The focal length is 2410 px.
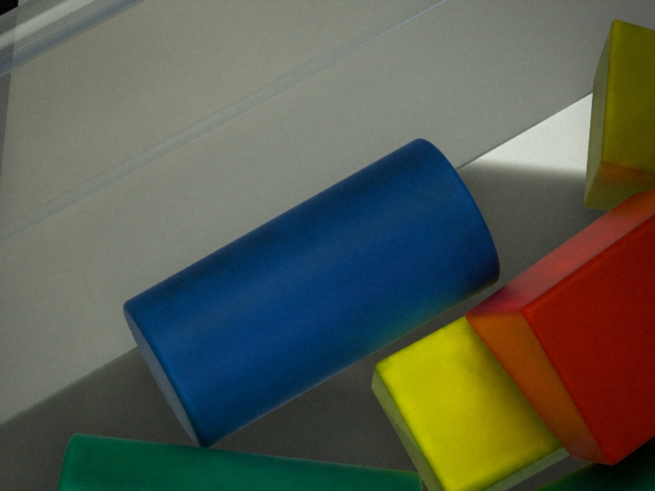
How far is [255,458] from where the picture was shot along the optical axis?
41.4 centimetres

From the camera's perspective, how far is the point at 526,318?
386 mm

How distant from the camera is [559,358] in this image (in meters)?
0.389

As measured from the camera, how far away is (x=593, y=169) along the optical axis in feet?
1.435

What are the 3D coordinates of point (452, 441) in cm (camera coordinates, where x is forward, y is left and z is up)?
(42.0, -2.2, -3.4)

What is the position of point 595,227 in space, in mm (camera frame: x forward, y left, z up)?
(422, -47, 3)

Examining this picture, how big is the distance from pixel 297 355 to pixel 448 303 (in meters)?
0.030

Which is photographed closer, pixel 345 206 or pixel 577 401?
pixel 577 401

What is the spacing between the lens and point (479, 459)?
41.9cm

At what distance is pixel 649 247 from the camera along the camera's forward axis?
0.391 meters

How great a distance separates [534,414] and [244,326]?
5.4 cm

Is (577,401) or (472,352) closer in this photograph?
(577,401)

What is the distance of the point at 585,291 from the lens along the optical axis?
38.8 cm

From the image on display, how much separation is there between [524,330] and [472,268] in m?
0.031

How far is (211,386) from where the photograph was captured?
41.0 centimetres

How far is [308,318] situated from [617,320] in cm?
5.5

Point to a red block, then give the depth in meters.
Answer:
[634,301], 0.392 meters

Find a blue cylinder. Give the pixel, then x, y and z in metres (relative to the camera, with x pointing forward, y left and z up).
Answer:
[281,335], at (0.412, 0.008, -0.015)
